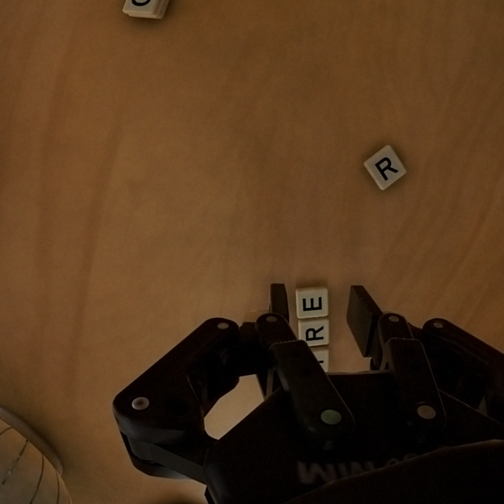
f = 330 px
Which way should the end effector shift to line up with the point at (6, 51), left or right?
left
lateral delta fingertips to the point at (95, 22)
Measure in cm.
12.7 cm to the left
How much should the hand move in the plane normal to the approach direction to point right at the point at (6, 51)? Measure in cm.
20.1 cm to the left, 16.1 cm up
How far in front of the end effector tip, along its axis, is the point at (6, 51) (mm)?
about 23 mm
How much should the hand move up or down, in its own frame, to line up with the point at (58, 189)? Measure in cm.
6.0 cm up
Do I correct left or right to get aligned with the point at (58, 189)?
left
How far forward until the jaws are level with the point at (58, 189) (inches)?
about 0.9 in
